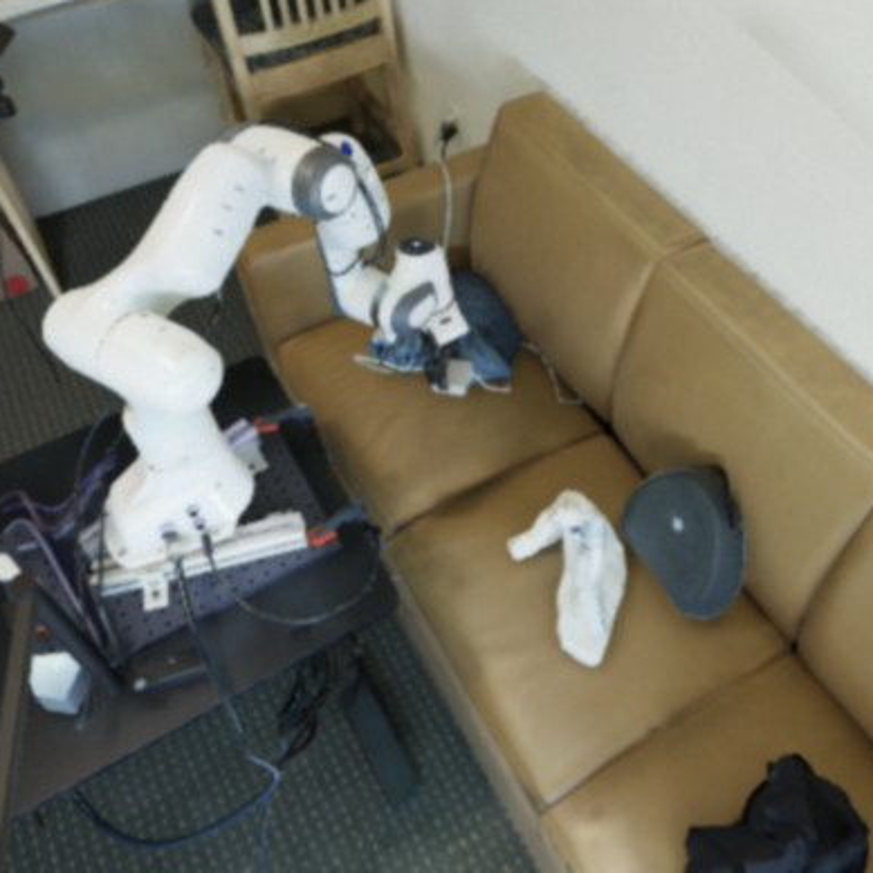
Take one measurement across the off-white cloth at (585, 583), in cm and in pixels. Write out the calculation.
Physical size ≈ 24.5 cm
Endpoints: (545, 509), (610, 630)
Size in pixels = √((610 − 545)² + (630 − 509)²) = 137 px
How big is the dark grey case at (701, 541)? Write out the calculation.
Physical size ≈ 24.4 cm
Endpoints: (653, 476), (738, 590)
Size in pixels = √((738 − 653)² + (590 − 476)²) = 142 px
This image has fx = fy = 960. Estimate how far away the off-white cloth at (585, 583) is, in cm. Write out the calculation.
Depth = focal length × physical size ÷ size in pixels = 960 × 24.5 ÷ 137 = 171.7 cm
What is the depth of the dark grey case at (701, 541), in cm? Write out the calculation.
Depth = focal length × physical size ÷ size in pixels = 960 × 24.4 ÷ 142 = 165.0 cm
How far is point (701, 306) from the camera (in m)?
1.71
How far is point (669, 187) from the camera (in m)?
1.91
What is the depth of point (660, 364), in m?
1.78
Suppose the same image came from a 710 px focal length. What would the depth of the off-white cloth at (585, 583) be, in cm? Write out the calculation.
Depth = focal length × physical size ÷ size in pixels = 710 × 24.5 ÷ 137 = 127.0 cm
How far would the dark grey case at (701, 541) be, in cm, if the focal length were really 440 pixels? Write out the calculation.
Depth = focal length × physical size ÷ size in pixels = 440 × 24.4 ÷ 142 = 75.6 cm
